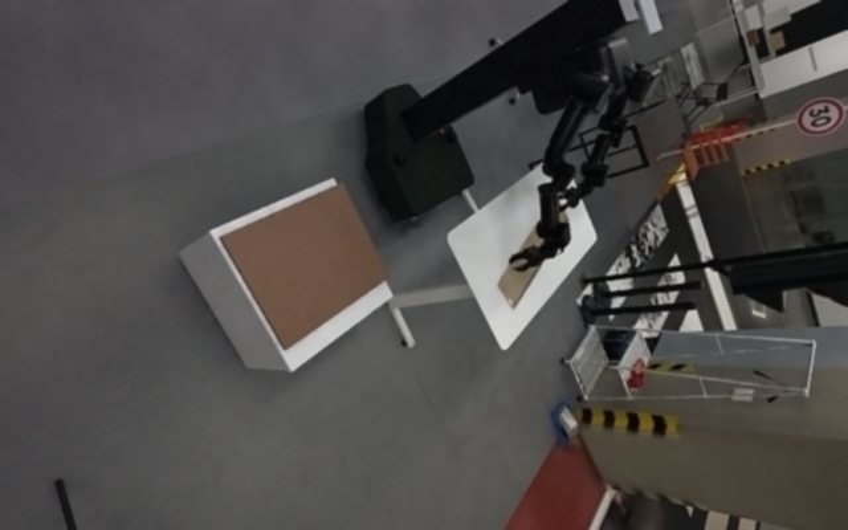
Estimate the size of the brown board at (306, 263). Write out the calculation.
Real span ≈ 46.7 cm
Opposite edges: (280, 210), (333, 316)
Span in the image = √((333 − 280)² + (316 − 210)²) = 119 px
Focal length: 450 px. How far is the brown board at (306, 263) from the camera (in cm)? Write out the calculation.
Depth = focal length × real span / span in the image = 450 × 46.7 / 119 = 176.6 cm
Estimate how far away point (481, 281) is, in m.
1.98
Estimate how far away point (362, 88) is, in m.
2.71
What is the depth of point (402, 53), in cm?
299.4
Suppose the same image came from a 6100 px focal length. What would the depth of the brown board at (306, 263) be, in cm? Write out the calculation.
Depth = focal length × real span / span in the image = 6100 × 46.7 / 119 = 2393.9 cm
